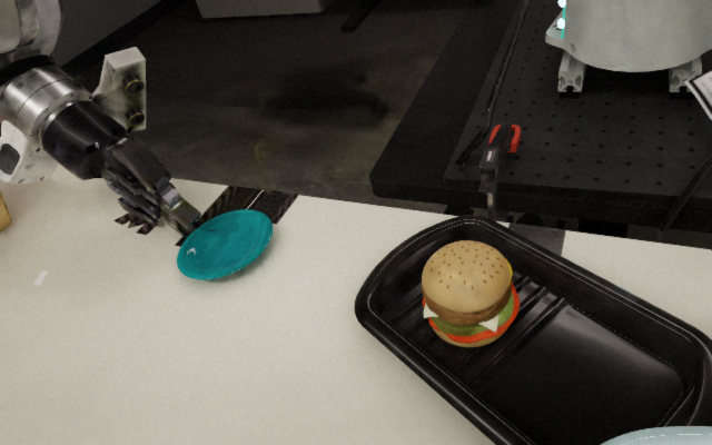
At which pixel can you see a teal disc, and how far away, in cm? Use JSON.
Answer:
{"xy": [225, 240], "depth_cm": 56.4}

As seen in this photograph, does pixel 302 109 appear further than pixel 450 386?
Yes

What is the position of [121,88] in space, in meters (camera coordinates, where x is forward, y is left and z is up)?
(0.596, 0.266, 0.152)

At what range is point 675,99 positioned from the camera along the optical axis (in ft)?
1.837

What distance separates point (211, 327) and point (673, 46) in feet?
1.698

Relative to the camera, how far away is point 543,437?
34.8 cm

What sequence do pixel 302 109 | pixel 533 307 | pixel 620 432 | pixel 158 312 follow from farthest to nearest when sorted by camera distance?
pixel 302 109 → pixel 158 312 → pixel 533 307 → pixel 620 432

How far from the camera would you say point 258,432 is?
1.300 ft

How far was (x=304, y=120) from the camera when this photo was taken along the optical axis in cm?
228.0

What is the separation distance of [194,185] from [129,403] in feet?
0.989

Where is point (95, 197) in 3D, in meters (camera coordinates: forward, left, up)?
(0.695, 0.345, 0.033)

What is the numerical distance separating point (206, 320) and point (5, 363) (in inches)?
8.00

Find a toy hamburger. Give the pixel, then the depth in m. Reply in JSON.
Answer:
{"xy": [463, 280], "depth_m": 0.379}

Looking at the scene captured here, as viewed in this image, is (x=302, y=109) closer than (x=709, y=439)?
No

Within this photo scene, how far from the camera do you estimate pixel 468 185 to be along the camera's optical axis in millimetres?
543

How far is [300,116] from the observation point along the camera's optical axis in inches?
91.15

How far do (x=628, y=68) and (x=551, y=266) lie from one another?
25.0cm

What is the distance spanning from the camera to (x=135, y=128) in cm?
67.6

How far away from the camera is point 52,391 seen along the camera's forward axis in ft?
1.534
